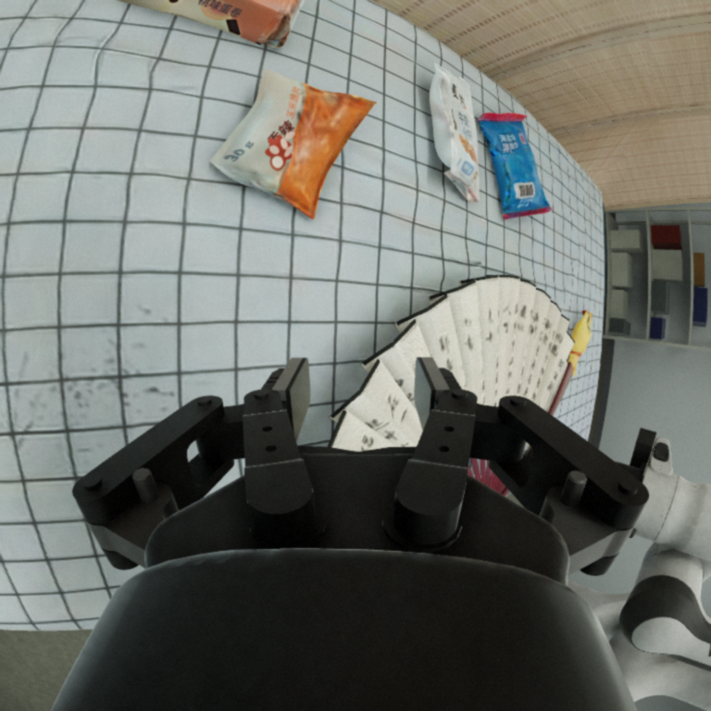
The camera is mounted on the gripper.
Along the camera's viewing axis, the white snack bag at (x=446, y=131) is 34 centimeters out.
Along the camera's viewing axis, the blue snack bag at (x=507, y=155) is 43 centimeters out.
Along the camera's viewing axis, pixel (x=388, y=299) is 36 centimeters out.
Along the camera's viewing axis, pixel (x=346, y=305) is 34 centimeters out.
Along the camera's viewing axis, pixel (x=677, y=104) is 53 centimeters out.
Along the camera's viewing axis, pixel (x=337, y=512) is 7 centimeters out.
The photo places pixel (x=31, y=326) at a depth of 18 centimeters.
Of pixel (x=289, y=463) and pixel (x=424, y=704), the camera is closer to pixel (x=424, y=704).
